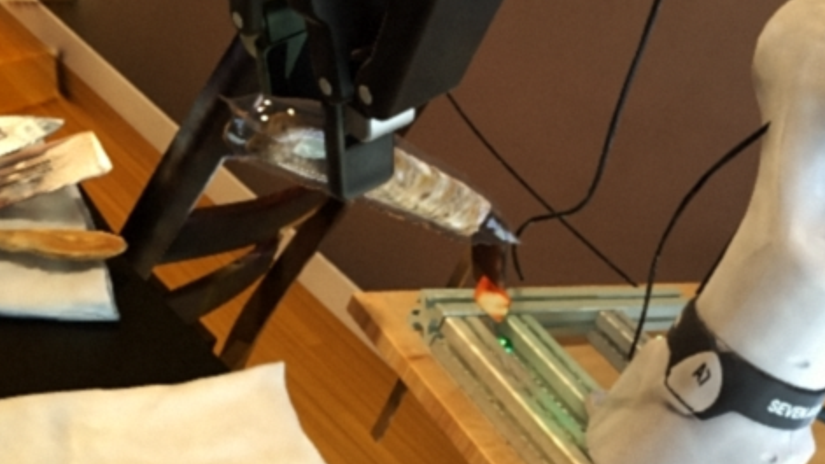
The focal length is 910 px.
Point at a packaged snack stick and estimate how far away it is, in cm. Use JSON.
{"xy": [435, 193], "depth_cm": 32.4}
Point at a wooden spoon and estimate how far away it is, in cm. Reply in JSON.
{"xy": [88, 240], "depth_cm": 65.5}
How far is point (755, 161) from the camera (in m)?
1.620
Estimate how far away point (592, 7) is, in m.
1.769
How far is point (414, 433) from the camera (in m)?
1.962
